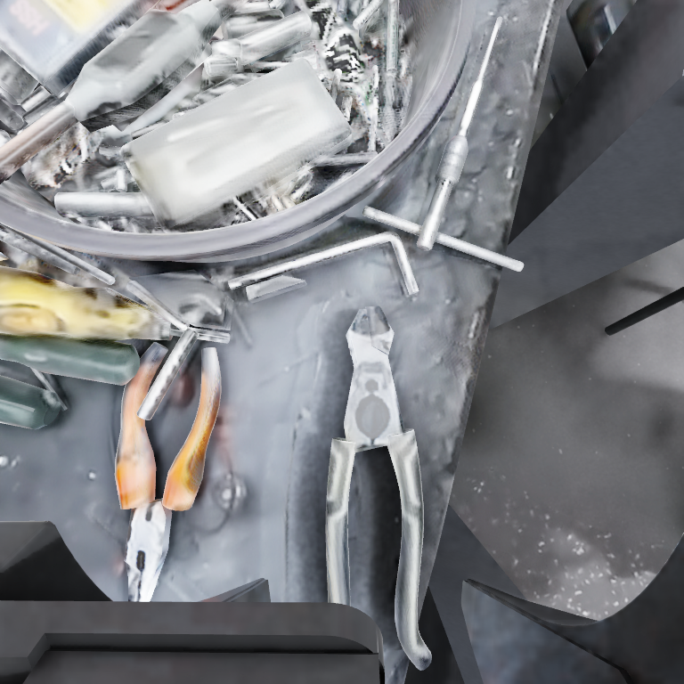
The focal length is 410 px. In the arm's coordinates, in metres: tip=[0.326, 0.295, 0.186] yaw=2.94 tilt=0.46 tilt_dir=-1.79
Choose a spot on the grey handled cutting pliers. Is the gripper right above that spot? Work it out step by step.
Grey handled cutting pliers: at (378, 427)
Where the gripper would land: (361, 515)
Gap right in the picture ≈ 0.009 m
Gap up in the picture ≈ 0.050 m
Picture right, in the arm's axes = (cos(yaw), sin(yaw)) = (cos(2.94), sin(2.94)) = (-0.980, 0.200)
Picture up, in the arm's axes = (-sin(yaw), cos(yaw)) = (-0.200, -0.980)
Move = gap right × picture right + gap up × picture up = 0.009 × (-0.980, 0.200) + 0.050 × (-0.200, -0.980) = (-0.019, -0.047) m
Goal = tip + move = (0.326, 0.295) + (-0.019, -0.047) = (0.307, 0.248) m
Distance to move = √((-0.019)² + (-0.047)²) = 0.051 m
Lined up (within 0.02 m)? 0.051 ≥ 0.02, so no
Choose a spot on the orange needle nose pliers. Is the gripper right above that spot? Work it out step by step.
Orange needle nose pliers: at (142, 588)
Where the gripper would land: (361, 515)
Gap right in the picture ≈ -0.119 m
Gap up in the picture ≈ -0.033 m
Picture right, in the arm's axes = (cos(yaw), sin(yaw)) = (cos(2.94), sin(2.94)) = (-0.980, 0.200)
Picture up, in the arm's axes = (-sin(yaw), cos(yaw)) = (-0.200, -0.980)
Move = gap right × picture right + gap up × picture up = -0.119 × (-0.980, 0.200) + (-0.033) × (-0.200, -0.980) = (0.123, 0.009) m
Goal = tip + move = (0.326, 0.295) + (0.123, 0.009) = (0.449, 0.304) m
Distance to move = √(0.123² + 0.009²) = 0.123 m
Lined up (within 0.02 m)? 0.123 ≥ 0.02, so no
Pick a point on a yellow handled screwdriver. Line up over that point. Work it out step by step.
Yellow handled screwdriver: at (38, 302)
Where the gripper would land: (361, 515)
Gap right in the picture ≈ -0.155 m
Gap up in the picture ≈ 0.114 m
Picture right, in the arm's axes = (cos(yaw), sin(yaw)) = (cos(2.94), sin(2.94)) = (-0.980, 0.200)
Picture up, in the arm's axes = (-sin(yaw), cos(yaw)) = (-0.200, -0.980)
Move = gap right × picture right + gap up × picture up = -0.155 × (-0.980, 0.200) + 0.114 × (-0.200, -0.980) = (0.129, -0.143) m
Goal = tip + move = (0.326, 0.295) + (0.129, -0.143) = (0.455, 0.152) m
Distance to move = √(0.129² + (-0.143)²) = 0.193 m
Already lined up (within 0.02 m)? 0.193 ≥ 0.02, so no
